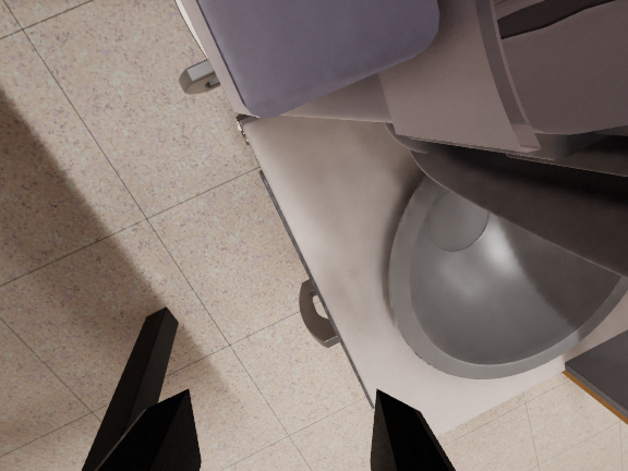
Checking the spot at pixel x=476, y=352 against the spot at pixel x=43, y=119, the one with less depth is the spot at pixel x=476, y=352.
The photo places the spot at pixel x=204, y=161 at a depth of 58.2 cm.
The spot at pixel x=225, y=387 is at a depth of 74.4 cm.
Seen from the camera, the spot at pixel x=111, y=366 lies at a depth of 67.0 cm.
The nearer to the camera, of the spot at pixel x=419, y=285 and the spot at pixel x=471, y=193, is the spot at pixel x=471, y=193.
